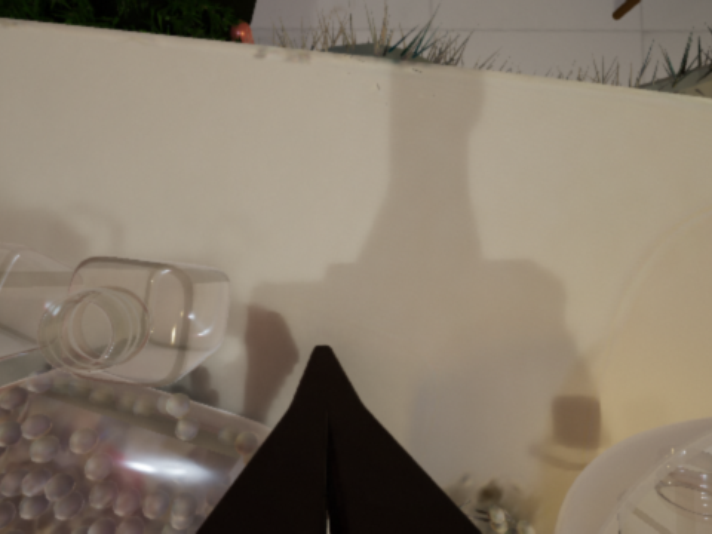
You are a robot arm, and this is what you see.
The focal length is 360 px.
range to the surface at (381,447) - 6.2 centimeters
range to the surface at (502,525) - 12.5 centimeters
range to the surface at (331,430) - 6.6 centimeters
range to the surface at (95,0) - 44.4 centimeters
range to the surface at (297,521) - 4.6 centimeters
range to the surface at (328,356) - 9.7 centimeters
